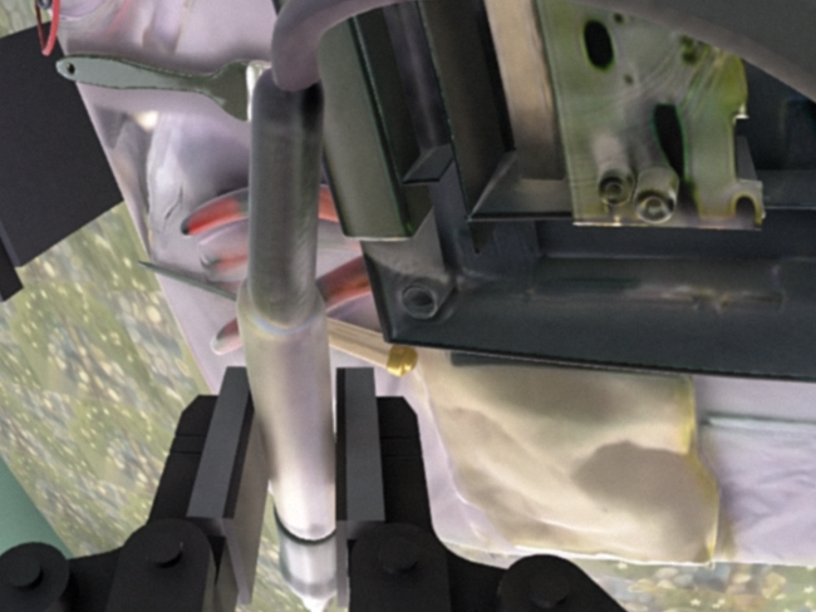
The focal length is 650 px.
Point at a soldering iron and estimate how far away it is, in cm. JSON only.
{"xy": [284, 231], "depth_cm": 6.9}
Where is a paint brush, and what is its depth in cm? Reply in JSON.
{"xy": [112, 65], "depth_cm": 23.8}
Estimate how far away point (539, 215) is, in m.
0.145
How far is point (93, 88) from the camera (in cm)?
25.8
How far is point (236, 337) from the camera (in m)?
0.272
